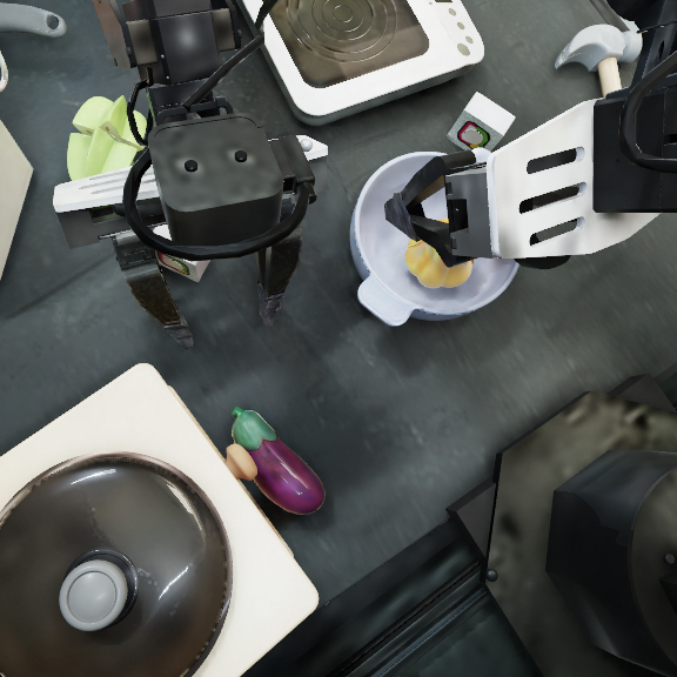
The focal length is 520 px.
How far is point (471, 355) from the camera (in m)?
0.406
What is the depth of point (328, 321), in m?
0.399
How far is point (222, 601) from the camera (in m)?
0.242
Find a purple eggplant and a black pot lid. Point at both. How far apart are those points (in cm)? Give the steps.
Purple eggplant: at (290, 483), depth ≈ 33.6 cm
Black pot lid: at (126, 567), depth ≈ 23.2 cm
Offset in the image plane ≈ 7.3 cm
Depth offset = 33.6 - 23.2 = 10.4 cm
Straight-line distance = √(offset in the image plane² + depth offset²) = √(7.3² + 10.4²) = 12.7 cm
